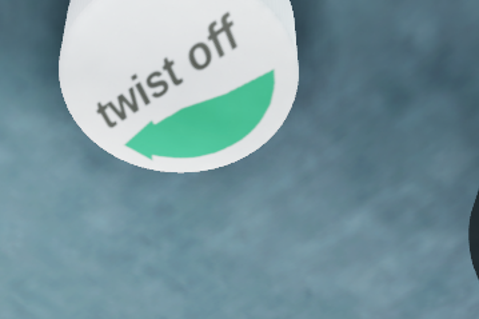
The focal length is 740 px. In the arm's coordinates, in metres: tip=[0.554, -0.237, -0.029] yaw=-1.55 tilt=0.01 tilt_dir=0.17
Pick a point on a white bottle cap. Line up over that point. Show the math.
White bottle cap: at (191, 75)
Going straight down, the gripper lands at: (210, 87)
Error right in the image ≈ -0.003 m
Error up in the image ≈ 0.002 m
Image right, in the arm's axes = (cos(yaw), sin(yaw)) = (cos(-1.55), sin(-1.55)) = (0.021, -1.000)
Image up, in the arm's axes = (-sin(yaw), cos(yaw)) = (1.000, 0.021)
Move = error right · image right + error up · image up = -0.003 · (0.021, -1.000) + 0.002 · (1.000, 0.021) = (0.002, 0.003) m
Target = tip + move = (0.554, -0.237) + (0.002, 0.003) = (0.556, -0.234) m
Distance to move = √(0.002² + 0.003²) = 0.004 m
Already lined up (within 0.02 m)? 0.004 < 0.02, so yes
